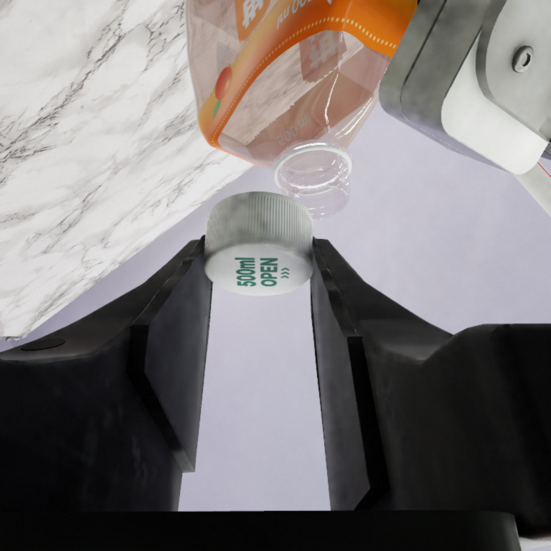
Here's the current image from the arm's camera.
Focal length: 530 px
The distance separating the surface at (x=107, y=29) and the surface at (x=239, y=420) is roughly 0.575 m.
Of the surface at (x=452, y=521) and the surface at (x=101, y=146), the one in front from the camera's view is the surface at (x=452, y=521).
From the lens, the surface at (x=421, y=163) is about 0.800 m away.
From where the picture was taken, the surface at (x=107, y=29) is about 0.407 m away.
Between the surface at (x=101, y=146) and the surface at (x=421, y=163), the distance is 0.481 m.
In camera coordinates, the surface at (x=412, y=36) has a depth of 0.127 m.
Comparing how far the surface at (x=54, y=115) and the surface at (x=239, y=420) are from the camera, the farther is the surface at (x=239, y=420).
